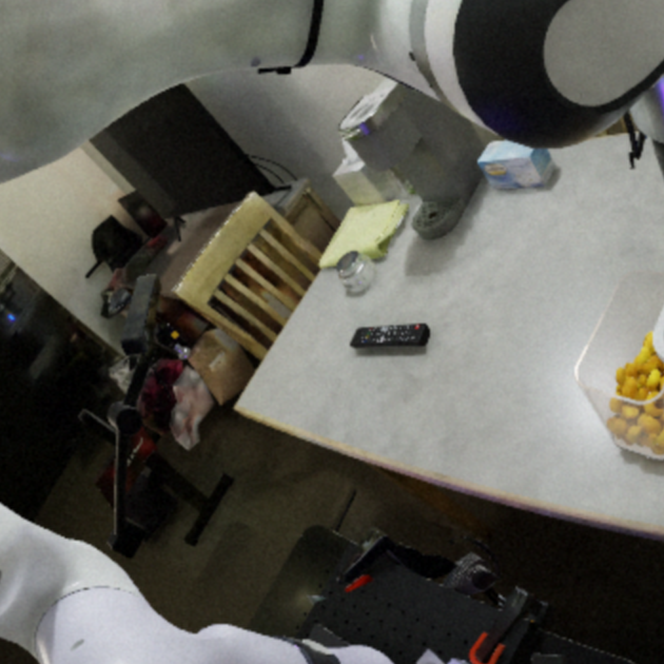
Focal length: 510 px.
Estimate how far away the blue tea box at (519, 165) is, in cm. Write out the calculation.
True size ≈ 15.6 cm
Edge pixels: (479, 165), (555, 165)
Apparent size = 555 - 479 = 76 px
Distance = focal length · true size / apparent size = 510 · 15.6 / 76 = 104.7 cm
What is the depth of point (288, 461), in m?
2.00
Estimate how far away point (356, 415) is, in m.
0.85
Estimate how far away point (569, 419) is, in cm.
61.7
